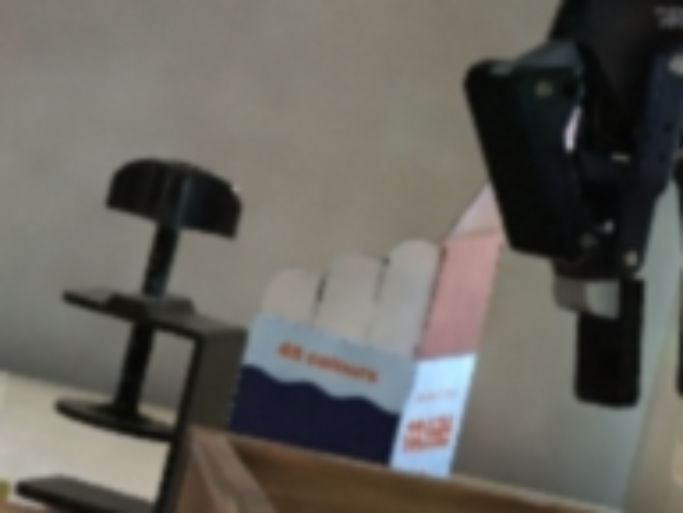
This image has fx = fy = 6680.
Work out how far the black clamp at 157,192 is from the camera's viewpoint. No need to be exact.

Approx. 2.2 meters.

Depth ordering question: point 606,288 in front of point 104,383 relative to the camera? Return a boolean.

True

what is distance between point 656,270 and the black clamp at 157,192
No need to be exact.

Approx. 0.9 meters.

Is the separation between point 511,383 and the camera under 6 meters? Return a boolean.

True

